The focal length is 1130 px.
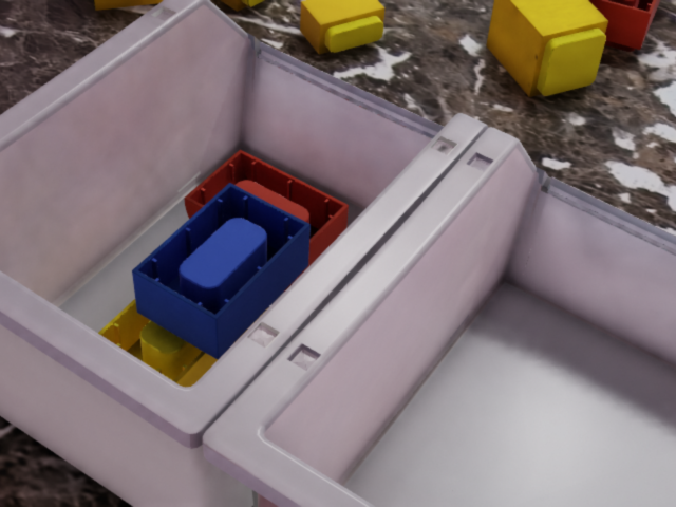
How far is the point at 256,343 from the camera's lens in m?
0.280

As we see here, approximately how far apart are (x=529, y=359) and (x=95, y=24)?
9.86 inches

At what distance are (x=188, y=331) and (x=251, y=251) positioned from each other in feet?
0.102

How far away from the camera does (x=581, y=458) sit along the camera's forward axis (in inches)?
13.90

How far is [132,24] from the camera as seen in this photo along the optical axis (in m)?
0.369

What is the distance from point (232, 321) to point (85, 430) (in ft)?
0.172

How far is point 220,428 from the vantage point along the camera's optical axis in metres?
0.263

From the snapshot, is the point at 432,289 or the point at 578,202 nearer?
the point at 432,289

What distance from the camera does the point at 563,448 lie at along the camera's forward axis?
0.355 m

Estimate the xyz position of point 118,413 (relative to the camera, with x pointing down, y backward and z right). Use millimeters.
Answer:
(43, -300, -59)

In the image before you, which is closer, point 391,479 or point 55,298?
point 391,479

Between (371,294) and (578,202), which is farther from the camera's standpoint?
(578,202)

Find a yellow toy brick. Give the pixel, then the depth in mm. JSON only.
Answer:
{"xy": [521, 29], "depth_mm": 470}

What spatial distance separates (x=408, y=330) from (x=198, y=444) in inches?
3.42

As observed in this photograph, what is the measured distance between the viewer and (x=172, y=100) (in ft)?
1.287

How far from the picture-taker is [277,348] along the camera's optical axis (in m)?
0.280

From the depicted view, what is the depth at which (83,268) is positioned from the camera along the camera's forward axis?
1.284 ft

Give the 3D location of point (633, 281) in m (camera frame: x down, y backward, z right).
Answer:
(0.009, -0.374, 0.098)
